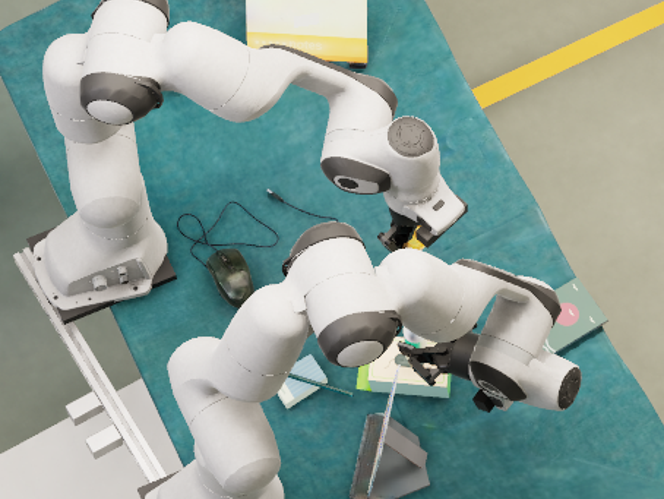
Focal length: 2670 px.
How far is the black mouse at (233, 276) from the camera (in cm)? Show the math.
True size ≈ 6.1 cm
Opposite edges: (216, 285), (249, 269)
Size in the image = √((249 - 216)² + (285 - 269)²) = 37 px
Depth = focal length × true size / size in the image = 2670 × 6.1 / 37 = 440.2 cm
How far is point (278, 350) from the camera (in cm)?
377.4
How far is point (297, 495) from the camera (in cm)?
430.0
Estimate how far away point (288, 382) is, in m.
4.367
